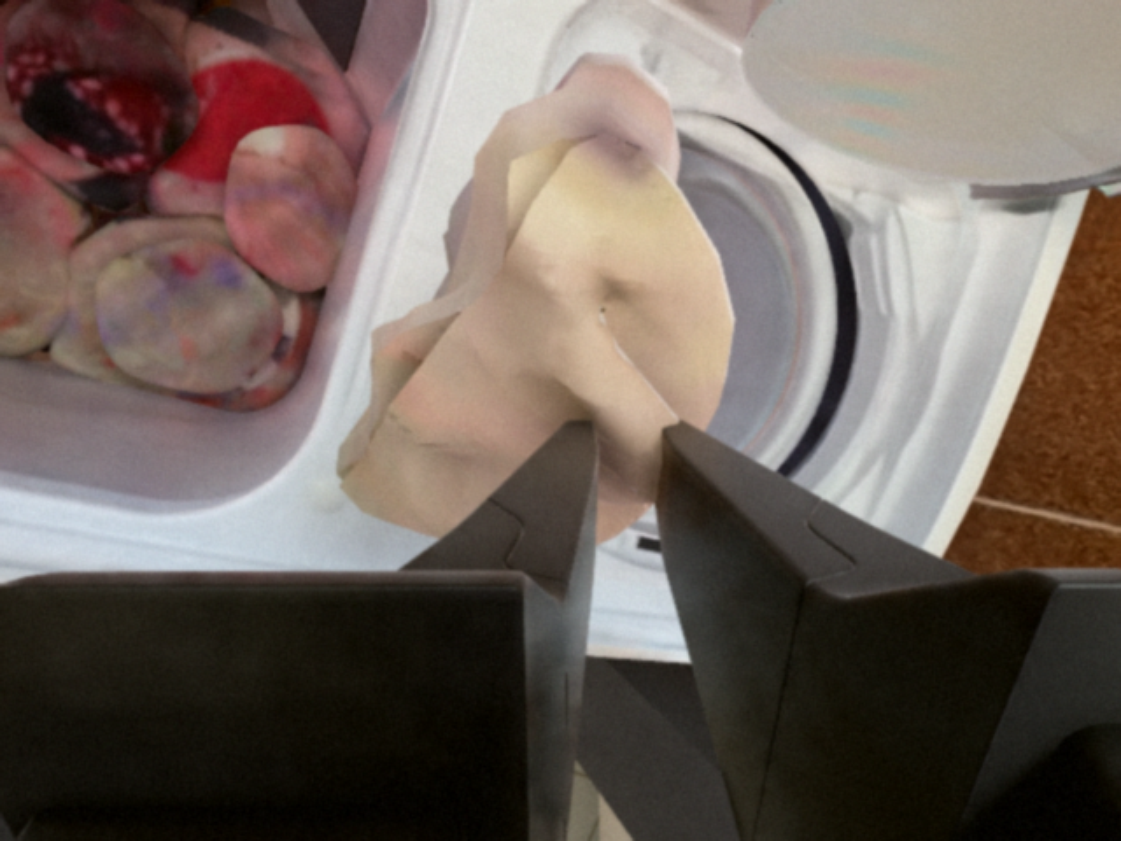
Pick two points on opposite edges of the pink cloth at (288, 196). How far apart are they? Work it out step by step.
True size ≈ 11.7 cm
Edge pixels: (268, 276), (307, 126)
Size in pixels = √((307 − 268)² + (276 − 126)²) = 155 px
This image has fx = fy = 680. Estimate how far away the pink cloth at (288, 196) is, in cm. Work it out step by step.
Depth = focal length × true size ÷ size in pixels = 680 × 11.7 ÷ 155 = 51.3 cm
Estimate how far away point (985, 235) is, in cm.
35.7
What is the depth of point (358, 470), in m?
0.165
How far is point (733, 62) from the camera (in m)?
0.299
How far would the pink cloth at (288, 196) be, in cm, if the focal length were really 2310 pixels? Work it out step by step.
Depth = focal length × true size ÷ size in pixels = 2310 × 11.7 ÷ 155 = 174.4 cm
